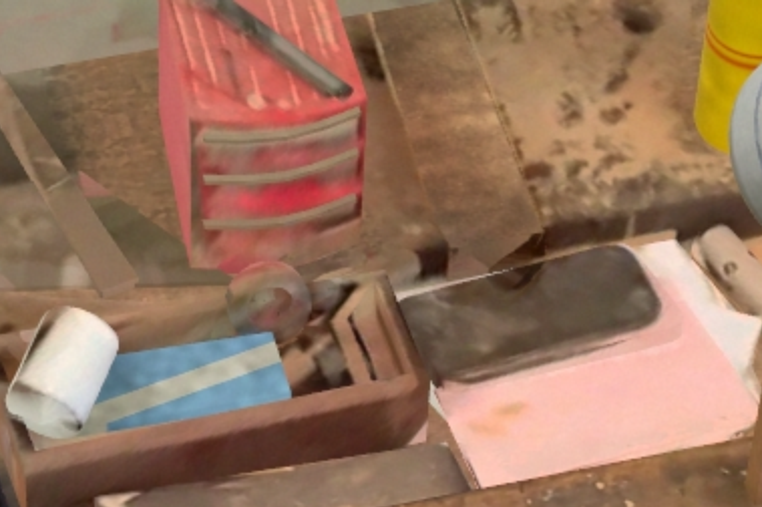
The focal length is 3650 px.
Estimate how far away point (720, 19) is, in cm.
243.6
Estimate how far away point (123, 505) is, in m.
2.351
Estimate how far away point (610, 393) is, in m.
2.418
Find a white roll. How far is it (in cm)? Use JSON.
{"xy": [87, 357], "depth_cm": 234.2}
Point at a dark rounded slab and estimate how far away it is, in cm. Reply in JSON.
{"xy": [565, 330], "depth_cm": 243.6}
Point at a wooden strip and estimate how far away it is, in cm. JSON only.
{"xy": [47, 163], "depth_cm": 249.4}
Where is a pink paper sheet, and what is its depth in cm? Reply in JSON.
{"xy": [553, 441], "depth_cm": 238.9}
